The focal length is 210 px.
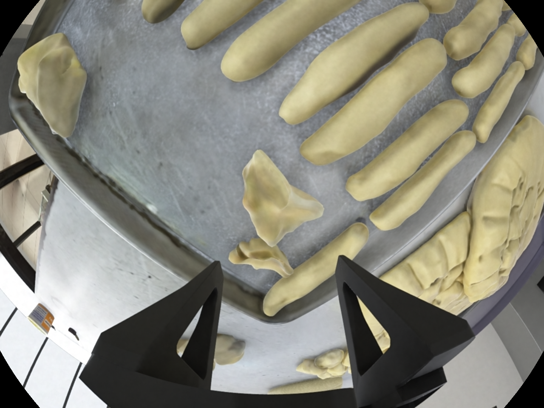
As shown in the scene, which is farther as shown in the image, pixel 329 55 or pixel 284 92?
pixel 284 92

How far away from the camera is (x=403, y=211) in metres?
0.165

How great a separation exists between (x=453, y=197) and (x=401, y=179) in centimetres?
8.5

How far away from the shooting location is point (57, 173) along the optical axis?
0.424ft

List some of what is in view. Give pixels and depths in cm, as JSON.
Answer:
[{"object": "yellow dough strip", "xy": [289, 290], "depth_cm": 20.5}]

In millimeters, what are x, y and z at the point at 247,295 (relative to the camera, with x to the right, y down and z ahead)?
(-28, 107, 232)

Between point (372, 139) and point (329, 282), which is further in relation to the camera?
point (329, 282)

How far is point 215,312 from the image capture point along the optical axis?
0.095 metres

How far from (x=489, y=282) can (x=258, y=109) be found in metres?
0.394

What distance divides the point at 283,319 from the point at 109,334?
0.228m

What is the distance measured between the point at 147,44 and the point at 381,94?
0.178 meters

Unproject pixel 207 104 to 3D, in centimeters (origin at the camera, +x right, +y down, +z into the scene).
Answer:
(-4.9, -7.5, 14.4)

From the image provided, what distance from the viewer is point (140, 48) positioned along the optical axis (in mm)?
114

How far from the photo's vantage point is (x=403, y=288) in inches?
9.06

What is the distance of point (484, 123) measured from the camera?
0.403 feet

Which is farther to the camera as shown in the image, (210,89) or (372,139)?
(372,139)

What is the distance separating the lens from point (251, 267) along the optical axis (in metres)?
0.224

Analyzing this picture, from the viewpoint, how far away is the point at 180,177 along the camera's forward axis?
0.561 ft
